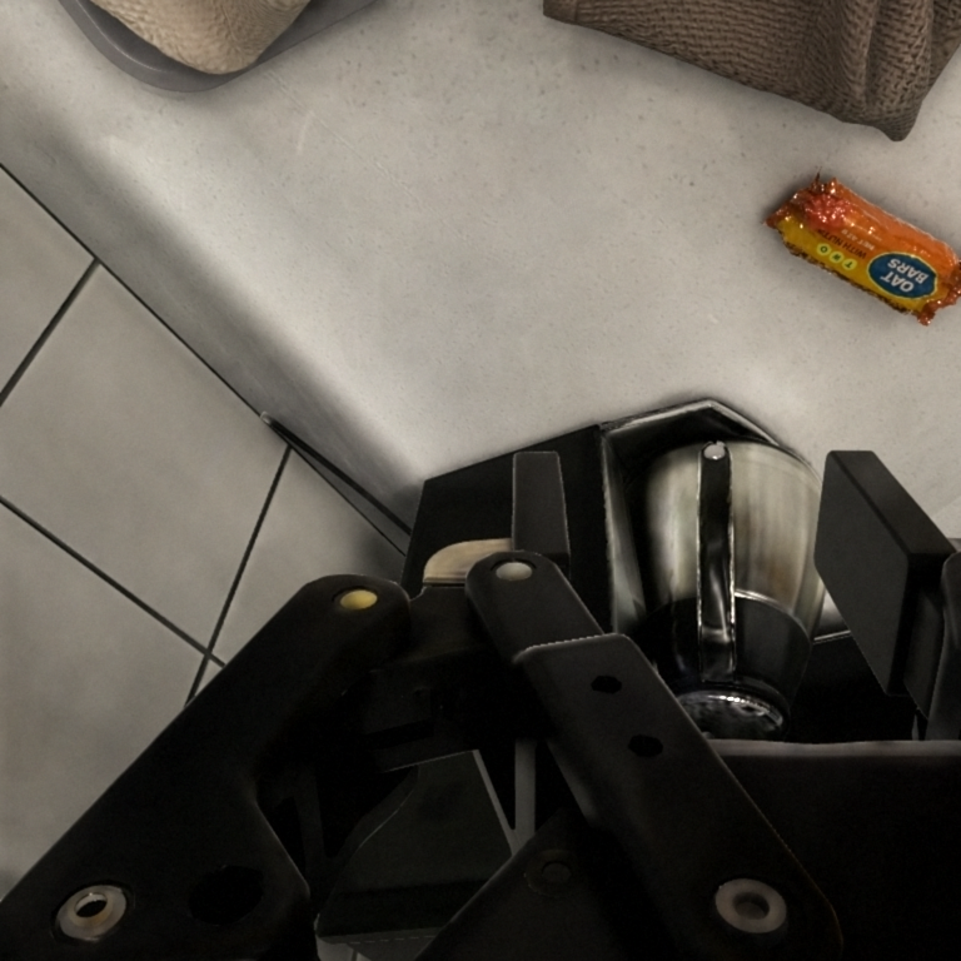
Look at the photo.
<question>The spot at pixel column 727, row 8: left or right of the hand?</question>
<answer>Right</answer>
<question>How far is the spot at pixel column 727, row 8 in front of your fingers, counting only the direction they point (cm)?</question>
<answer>40.6 centimeters</answer>
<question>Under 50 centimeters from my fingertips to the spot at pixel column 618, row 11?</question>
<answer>Yes</answer>
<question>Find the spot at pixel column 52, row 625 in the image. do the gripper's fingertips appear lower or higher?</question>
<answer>Higher</answer>
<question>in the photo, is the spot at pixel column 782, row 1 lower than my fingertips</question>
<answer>No</answer>
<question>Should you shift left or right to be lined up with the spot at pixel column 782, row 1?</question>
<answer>Right</answer>
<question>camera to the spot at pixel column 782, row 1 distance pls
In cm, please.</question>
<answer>49.8 centimeters</answer>
